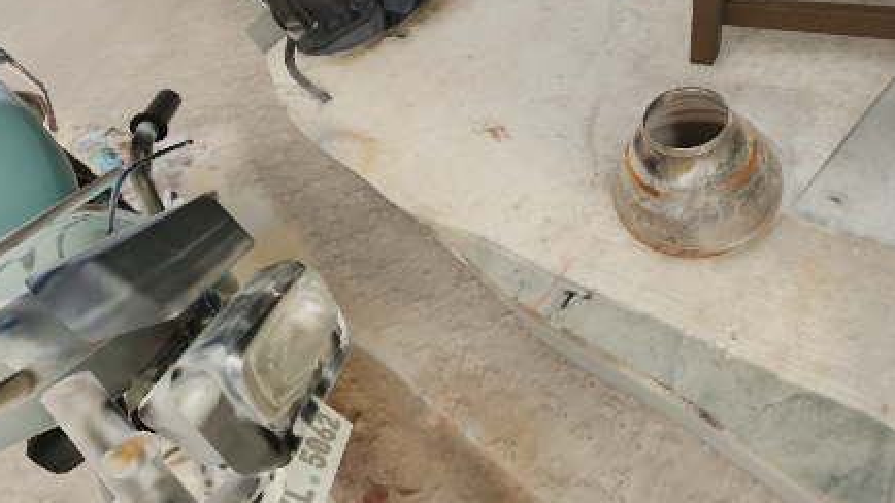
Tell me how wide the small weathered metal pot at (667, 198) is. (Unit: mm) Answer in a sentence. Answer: Measured across, the small weathered metal pot at (667, 198) comes to 233 mm.
